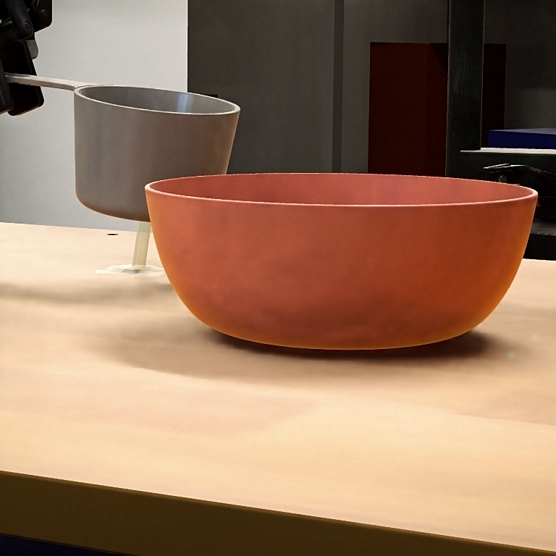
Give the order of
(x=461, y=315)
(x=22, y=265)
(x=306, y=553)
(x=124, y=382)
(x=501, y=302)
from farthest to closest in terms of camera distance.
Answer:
(x=22, y=265), (x=501, y=302), (x=461, y=315), (x=124, y=382), (x=306, y=553)

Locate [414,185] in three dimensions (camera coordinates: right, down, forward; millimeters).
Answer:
(65, -44, 868)

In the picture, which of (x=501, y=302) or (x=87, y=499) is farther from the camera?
(x=501, y=302)

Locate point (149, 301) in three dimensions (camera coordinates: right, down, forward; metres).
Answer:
(-0.064, 0.012, 0.902)

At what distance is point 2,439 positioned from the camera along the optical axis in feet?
1.940

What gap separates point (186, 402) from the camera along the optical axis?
655mm

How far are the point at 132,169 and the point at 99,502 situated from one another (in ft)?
1.282

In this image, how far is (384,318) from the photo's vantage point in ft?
2.404

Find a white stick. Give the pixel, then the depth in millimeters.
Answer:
[141,231], 1015 millimeters

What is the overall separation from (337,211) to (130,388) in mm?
107

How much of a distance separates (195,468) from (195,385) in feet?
0.438

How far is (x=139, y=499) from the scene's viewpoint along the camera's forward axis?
0.527 m

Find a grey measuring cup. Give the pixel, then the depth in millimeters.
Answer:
[128,149], 902 millimeters

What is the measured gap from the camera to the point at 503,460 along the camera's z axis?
57.2 centimetres

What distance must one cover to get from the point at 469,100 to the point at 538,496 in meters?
1.060

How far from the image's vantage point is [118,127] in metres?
0.900

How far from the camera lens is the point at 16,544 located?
2.174 m

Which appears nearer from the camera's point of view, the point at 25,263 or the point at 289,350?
the point at 289,350

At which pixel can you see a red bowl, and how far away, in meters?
[344, 265], 0.718 meters

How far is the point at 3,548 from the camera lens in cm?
217.1
